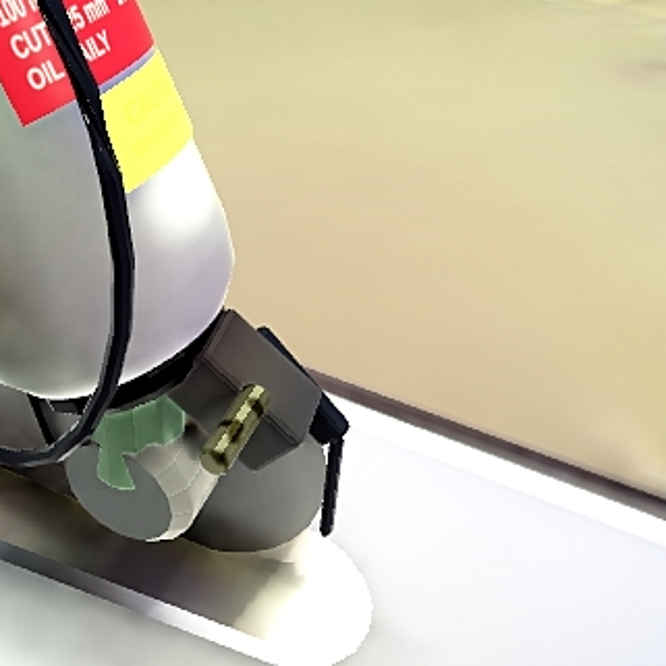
Query: If I'm looking through this camera, how far away is the black power cord at 119,283?
(A) 16.4 cm (B) 9.0 cm
Result: (A) 16.4 cm
Query: If I'm looking through this camera, how far away is the surface at 179,511?
(A) 26.8 cm (B) 18.9 cm (C) 13.3 cm
Result: (A) 26.8 cm
Query: If I'm looking through this camera, how far away is the surface at 656,459?
(A) 37.2 cm (B) 74.0 cm
Result: (A) 37.2 cm
Query: If I'm looking through this camera, how far away is the surface at 86,148?
(A) 9.1 cm (B) 4.2 cm (C) 19.9 cm (D) 1.9 cm
Result: (C) 19.9 cm
Query: If I'm looking through this camera, how far away is the surface at 567,229?
(A) 20.1 cm (B) 49.1 cm (C) 31.4 cm
Result: (B) 49.1 cm
Query: If I'm looking through this camera, how far away is the surface at 590,301?
(A) 44.4 cm (B) 31.7 cm
Result: (A) 44.4 cm
Query: Is the surface at 137,237 more distant from the camera than 45 cm?
(A) Yes (B) No
Result: (B) No
